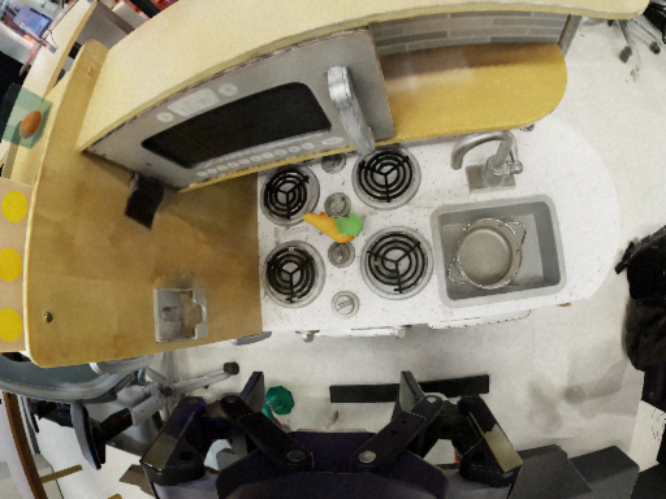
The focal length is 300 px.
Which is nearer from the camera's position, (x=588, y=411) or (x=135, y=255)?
(x=135, y=255)

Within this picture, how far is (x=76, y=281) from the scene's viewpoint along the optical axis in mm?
234

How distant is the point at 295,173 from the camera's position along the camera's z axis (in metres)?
0.620

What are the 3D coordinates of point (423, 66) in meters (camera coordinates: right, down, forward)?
(0.112, -0.227, 0.321)

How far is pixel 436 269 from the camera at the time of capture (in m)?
0.519

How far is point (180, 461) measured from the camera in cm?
8.1

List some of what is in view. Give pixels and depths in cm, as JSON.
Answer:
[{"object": "silver pot", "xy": [487, 248], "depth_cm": 55.6}, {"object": "carrot plush toy", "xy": [354, 224], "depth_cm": 53.3}, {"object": "tap spout", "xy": [463, 143], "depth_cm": 35.7}]

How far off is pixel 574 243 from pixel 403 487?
0.588 meters

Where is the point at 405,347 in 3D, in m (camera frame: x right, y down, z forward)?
(0.263, 0.358, 1.050)

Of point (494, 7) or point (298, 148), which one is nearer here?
point (494, 7)

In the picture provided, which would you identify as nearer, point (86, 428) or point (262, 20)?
point (262, 20)

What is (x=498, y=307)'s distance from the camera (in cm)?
47.9

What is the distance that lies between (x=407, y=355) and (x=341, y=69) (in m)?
1.027

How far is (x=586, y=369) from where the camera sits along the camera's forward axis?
2.701 feet

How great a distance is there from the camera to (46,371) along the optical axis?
530 mm

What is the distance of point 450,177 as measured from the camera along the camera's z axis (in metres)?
0.533

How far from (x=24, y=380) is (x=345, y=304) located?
817 mm

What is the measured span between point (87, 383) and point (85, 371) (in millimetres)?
66
